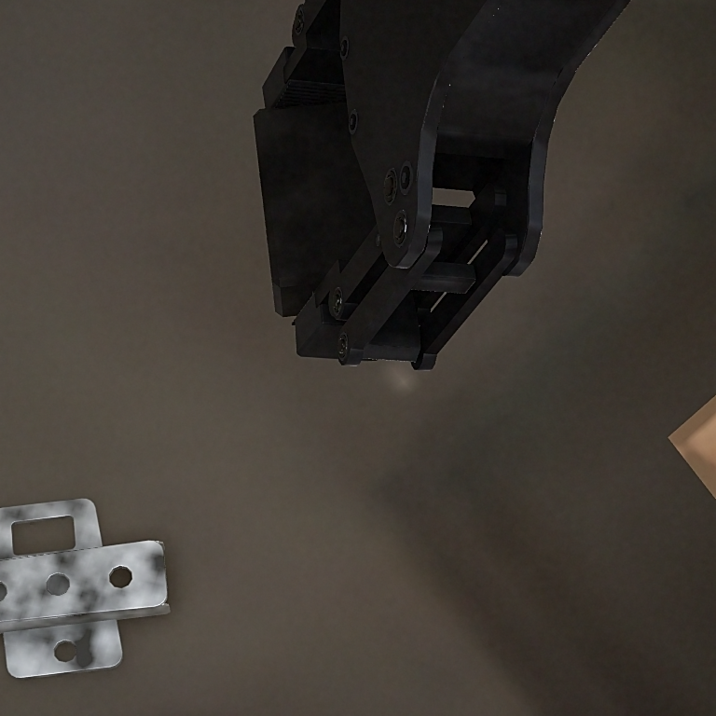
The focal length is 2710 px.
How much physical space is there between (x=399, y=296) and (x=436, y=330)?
2.0 cm

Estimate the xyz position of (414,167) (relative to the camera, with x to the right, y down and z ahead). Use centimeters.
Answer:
(1.0, -3.4, 48.1)

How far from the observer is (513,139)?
1.596 feet

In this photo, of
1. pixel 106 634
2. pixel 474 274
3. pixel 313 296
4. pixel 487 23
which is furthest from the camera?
pixel 106 634

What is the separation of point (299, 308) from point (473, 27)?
11.2 centimetres

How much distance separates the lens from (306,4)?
0.550 m

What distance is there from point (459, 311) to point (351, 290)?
0.023 meters

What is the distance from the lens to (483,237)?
50.4cm

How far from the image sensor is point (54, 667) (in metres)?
0.598

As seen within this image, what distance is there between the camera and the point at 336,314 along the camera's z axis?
1.726 feet

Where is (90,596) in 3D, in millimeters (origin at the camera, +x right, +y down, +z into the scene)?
(-59, 53, 600)

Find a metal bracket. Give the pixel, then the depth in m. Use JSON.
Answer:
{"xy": [87, 604], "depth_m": 0.599}

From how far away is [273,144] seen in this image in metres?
0.562

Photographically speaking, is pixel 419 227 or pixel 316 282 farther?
pixel 316 282

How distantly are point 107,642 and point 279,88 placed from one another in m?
0.131

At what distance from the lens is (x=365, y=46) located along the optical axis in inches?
20.01

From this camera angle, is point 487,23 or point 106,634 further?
point 106,634

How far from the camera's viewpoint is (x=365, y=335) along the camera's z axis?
514 mm
